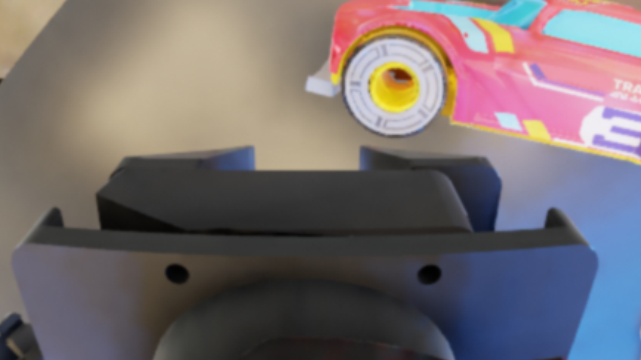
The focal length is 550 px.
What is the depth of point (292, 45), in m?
0.332
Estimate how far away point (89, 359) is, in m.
0.089
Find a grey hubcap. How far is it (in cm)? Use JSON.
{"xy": [357, 74], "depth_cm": 21.5}
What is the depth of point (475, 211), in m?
0.111
